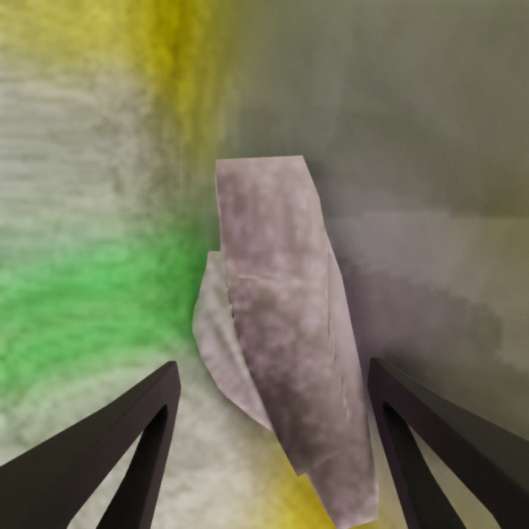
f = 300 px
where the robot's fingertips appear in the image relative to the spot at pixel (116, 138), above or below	below
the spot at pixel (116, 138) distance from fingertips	150mm
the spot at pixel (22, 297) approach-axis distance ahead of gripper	69mm
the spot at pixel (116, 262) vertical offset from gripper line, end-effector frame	up 5mm
